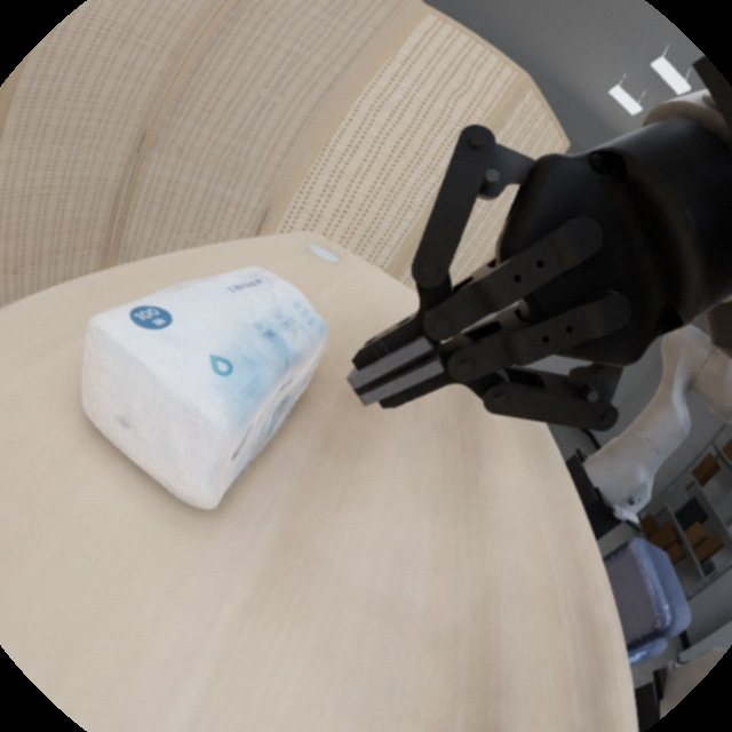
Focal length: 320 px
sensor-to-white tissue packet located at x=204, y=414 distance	11.3 cm
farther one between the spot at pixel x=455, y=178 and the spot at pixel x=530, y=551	The spot at pixel x=530, y=551
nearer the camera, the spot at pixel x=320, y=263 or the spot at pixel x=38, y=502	The spot at pixel x=38, y=502
